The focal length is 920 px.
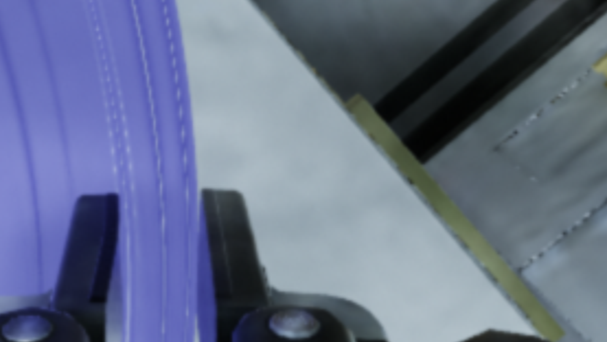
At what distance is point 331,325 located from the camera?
9.3 cm

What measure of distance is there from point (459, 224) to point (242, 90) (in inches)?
8.19

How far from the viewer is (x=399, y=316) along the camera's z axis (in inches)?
10.07

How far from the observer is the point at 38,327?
0.09 m

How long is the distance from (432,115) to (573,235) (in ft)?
1.33

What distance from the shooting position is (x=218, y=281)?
4.09 inches

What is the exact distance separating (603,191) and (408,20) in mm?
397

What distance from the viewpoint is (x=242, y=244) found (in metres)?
0.11

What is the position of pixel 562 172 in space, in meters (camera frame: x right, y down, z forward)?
(0.242, -0.001, 0.932)

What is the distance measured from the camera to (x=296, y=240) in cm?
24.3

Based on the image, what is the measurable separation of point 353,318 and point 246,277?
1.3 cm

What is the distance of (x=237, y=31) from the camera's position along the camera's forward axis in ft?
0.73

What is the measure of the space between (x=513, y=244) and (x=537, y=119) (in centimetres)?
19.4

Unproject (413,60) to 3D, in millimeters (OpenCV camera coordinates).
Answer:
(137, -142, 1202)

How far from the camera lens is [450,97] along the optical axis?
4.033 feet

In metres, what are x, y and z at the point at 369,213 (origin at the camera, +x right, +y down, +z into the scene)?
(0.016, 0.011, 0.244)

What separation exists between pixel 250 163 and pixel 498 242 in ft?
2.33

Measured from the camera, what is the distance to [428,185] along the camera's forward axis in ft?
1.33
